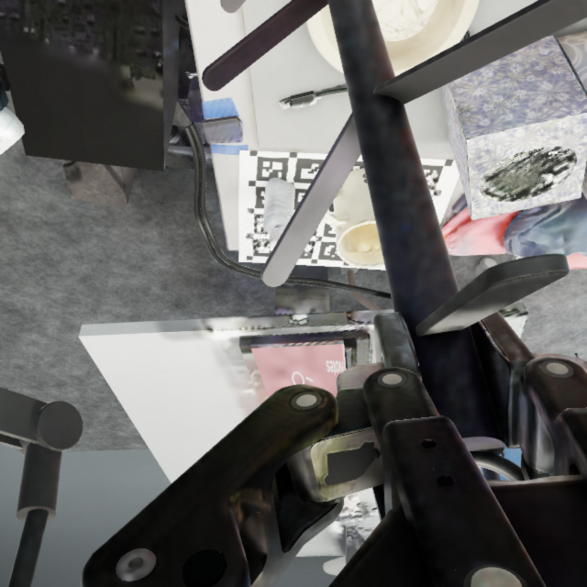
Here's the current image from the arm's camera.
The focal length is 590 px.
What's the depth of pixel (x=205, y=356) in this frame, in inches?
Roughly 43.1 inches.
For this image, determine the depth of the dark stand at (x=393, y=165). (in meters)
Roughly 0.193 meters.
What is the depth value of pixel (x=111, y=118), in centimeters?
Roughly 101.8 centimeters.
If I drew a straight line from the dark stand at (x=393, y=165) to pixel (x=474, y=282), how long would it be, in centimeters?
Roughly 10.7 centimeters.
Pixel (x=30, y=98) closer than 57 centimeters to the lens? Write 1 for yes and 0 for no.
0
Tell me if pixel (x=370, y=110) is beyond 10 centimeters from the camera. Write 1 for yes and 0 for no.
1
